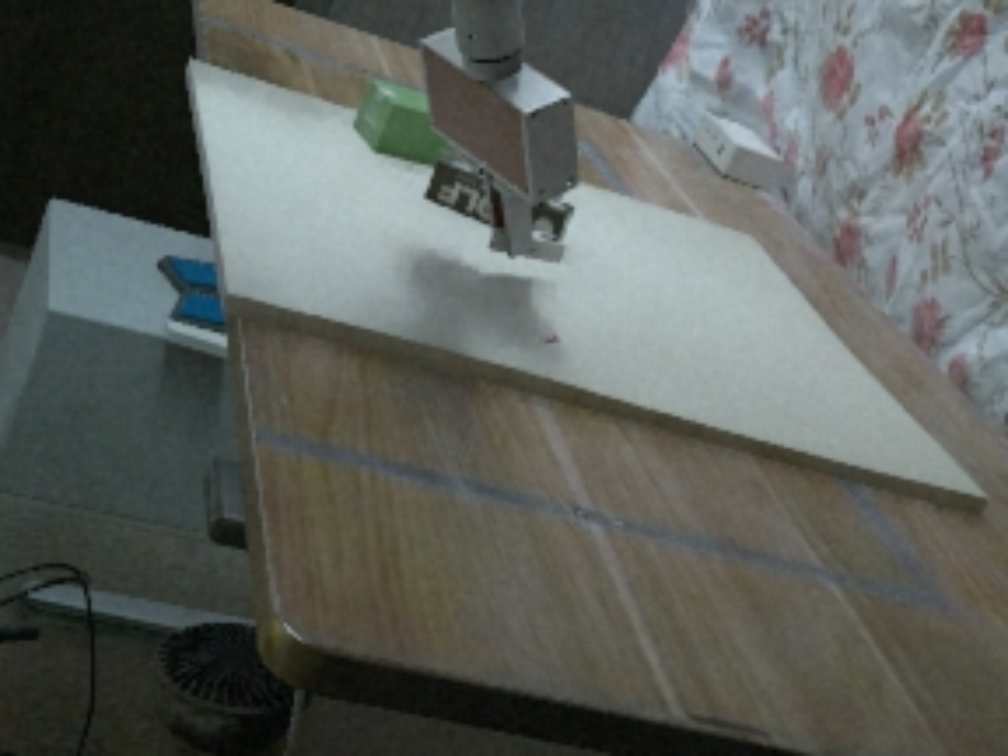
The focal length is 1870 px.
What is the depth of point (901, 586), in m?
1.28
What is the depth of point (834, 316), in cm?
189.9
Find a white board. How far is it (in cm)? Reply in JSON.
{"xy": [288, 243], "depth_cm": 140.8}
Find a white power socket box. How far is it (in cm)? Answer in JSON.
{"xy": [743, 166], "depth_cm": 233.3}
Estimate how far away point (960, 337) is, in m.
1.87
